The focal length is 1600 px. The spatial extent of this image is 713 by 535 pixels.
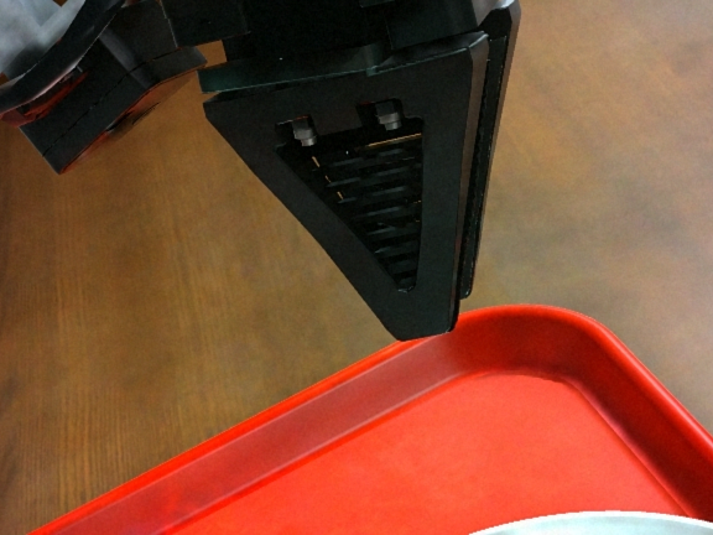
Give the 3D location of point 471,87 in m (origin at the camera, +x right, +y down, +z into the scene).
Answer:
(0.026, -0.041, 0.362)

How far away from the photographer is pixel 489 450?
49.3cm

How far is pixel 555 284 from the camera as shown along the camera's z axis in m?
0.553

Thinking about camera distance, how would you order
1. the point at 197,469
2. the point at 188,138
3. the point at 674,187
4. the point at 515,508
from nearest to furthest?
the point at 515,508 < the point at 197,469 < the point at 674,187 < the point at 188,138

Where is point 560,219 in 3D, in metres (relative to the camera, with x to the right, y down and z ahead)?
(0.074, -0.017, 0.583)

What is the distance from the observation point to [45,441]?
1.912ft

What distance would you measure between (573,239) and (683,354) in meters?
0.082

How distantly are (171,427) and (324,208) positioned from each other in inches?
7.83

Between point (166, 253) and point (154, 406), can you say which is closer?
point (154, 406)

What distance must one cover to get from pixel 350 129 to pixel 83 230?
33.2cm

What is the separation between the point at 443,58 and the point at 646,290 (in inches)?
7.78

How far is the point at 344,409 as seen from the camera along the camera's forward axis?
1.704 feet

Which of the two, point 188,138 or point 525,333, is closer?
point 525,333

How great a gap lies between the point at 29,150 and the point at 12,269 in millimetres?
107

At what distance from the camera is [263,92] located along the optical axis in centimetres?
37.2

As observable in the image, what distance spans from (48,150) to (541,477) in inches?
6.86

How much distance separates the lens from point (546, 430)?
19.32 inches

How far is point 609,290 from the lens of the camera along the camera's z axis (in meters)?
0.540

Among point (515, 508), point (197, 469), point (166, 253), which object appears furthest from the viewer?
point (166, 253)

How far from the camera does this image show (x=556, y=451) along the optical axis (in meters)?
0.482

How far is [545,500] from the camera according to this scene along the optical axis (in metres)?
0.467

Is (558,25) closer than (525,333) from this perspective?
No

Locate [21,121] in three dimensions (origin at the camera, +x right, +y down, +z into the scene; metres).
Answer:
(-0.080, -0.035, 0.382)
